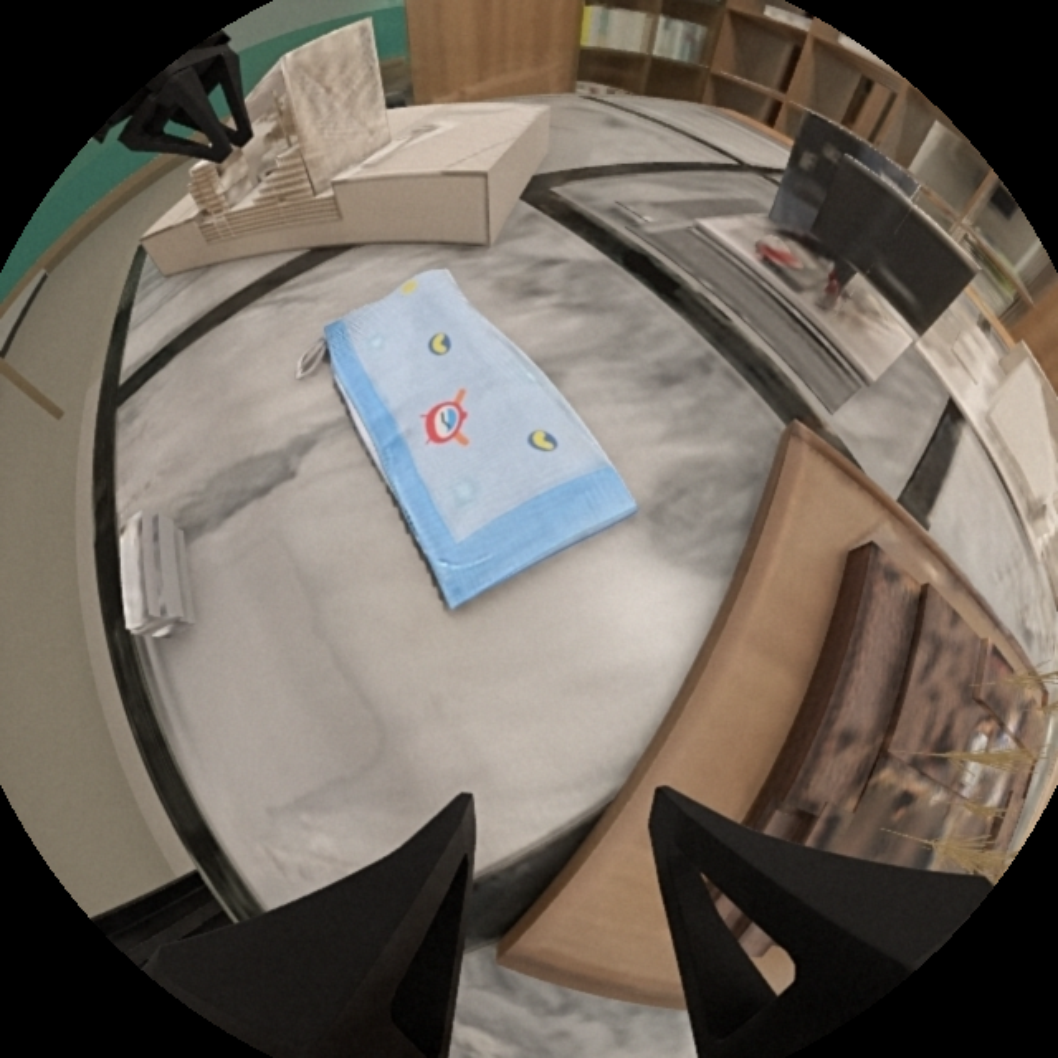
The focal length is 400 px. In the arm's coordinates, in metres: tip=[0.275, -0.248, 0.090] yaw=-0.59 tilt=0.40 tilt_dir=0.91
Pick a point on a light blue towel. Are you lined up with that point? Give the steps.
Light blue towel: pixel (528, 457)
Going straight down, the gripper lands at: (536, 725)
Gap right in the picture ≈ -0.006 m
Gap up in the picture ≈ 0.154 m
Picture right, in the arm's axes = (cos(yaw), sin(yaw)) = (cos(-0.59), sin(-0.59)) = (0.831, -0.556)
Picture up, in the arm's axes = (-sin(yaw), cos(yaw)) = (0.556, 0.831)
Move = gap right · picture right + gap up · picture up = -0.006 · (0.831, -0.556) + 0.154 · (0.556, 0.831) = (0.081, 0.131) m
Goal = tip + move = (0.275, -0.248) + (0.081, 0.131) = (0.356, -0.117) m
Distance to move = √(0.081² + 0.131²) = 0.154 m
Lined up (within 0.02 m)? 0.154 ≥ 0.02, so no
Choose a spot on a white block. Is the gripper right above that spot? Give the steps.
White block: pixel (181, 549)
Going straight down, the gripper lands at: (536, 725)
Gap right in the picture ≈ -0.270 m
Gap up in the picture ≈ 0.096 m
Picture right, in the arm's axes = (cos(yaw), sin(yaw)) = (cos(-0.59), sin(-0.59)) = (0.831, -0.556)
Picture up, in the arm's axes = (-sin(yaw), cos(yaw)) = (0.556, 0.831)
Move = gap right · picture right + gap up · picture up = -0.270 · (0.831, -0.556) + 0.096 · (0.556, 0.831) = (-0.171, 0.230) m
Goal = tip + move = (0.275, -0.248) + (-0.171, 0.230) = (0.104, -0.018) m
Distance to move = √((-0.171)² + 0.230²) = 0.287 m
Lined up (within 0.02 m)? 0.287 ≥ 0.02, so no
